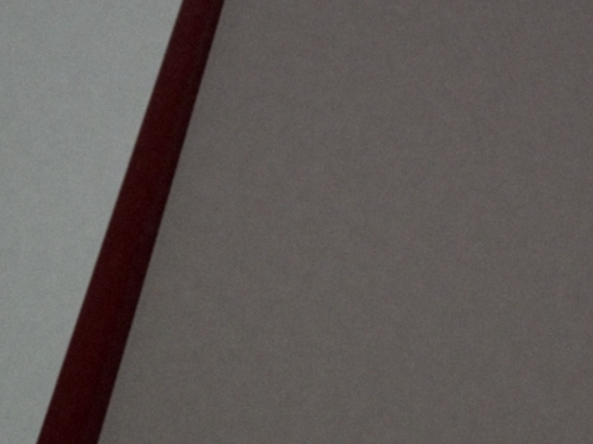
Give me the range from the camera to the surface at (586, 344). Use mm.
Approximately 70mm.

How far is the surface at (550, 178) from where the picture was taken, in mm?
Looks like 82mm.

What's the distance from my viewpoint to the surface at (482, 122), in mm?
87mm.

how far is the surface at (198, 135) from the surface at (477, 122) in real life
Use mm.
About 22mm, straight-line.

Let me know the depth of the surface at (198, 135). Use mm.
Depth: 89mm.

